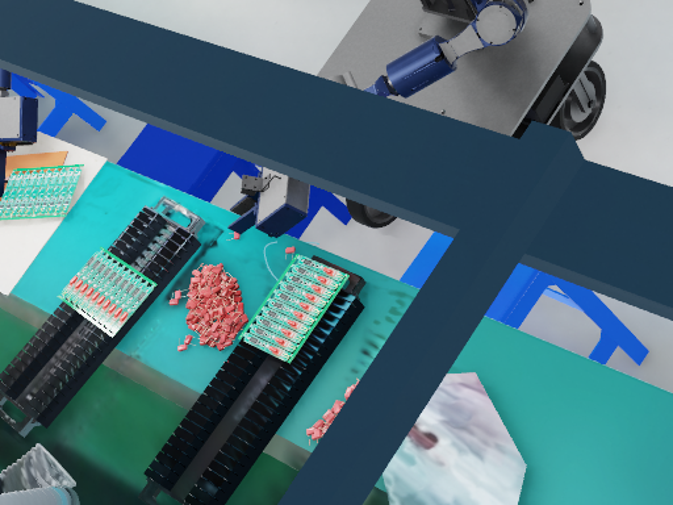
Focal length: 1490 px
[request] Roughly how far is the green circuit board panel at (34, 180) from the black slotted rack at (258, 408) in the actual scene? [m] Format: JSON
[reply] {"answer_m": 0.79}
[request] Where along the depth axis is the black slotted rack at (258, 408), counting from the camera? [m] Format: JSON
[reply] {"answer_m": 2.27}
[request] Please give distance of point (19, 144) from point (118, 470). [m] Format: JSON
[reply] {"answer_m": 0.75}
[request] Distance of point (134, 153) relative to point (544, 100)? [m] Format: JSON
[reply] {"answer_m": 0.89}
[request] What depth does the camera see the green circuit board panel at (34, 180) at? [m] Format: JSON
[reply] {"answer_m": 2.81}
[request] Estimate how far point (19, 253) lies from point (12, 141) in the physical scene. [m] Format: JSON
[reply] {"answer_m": 0.21}
